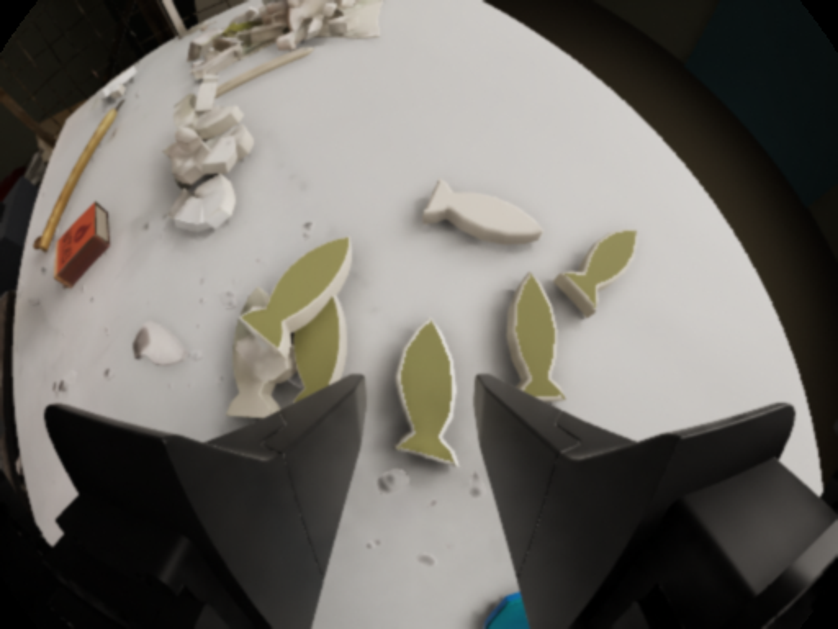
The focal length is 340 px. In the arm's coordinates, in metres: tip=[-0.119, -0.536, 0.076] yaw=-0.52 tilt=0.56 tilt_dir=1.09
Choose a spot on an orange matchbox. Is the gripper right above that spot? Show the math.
Orange matchbox: pixel (74, 257)
Where the gripper would land: (421, 397)
Error right in the image ≈ -0.243 m
Error up in the image ≈ 0.075 m
Image right, in the arm's axes = (cos(yaw), sin(yaw)) = (cos(-0.52), sin(-0.52)) = (0.868, -0.497)
Image up, in the arm's axes = (-sin(yaw), cos(yaw)) = (0.497, 0.868)
Move = error right * image right + error up * image up = -0.243 * (0.868, -0.497) + 0.075 * (0.497, 0.868) = (-0.174, 0.186) m
Target = tip + move = (-0.119, -0.536) + (-0.174, 0.186) = (-0.293, -0.350) m
Distance to move = sqrt((-0.174)^2 + 0.186^2) = 0.255 m
Lined up (within 0.02 m)? 0.255 >= 0.02, so no
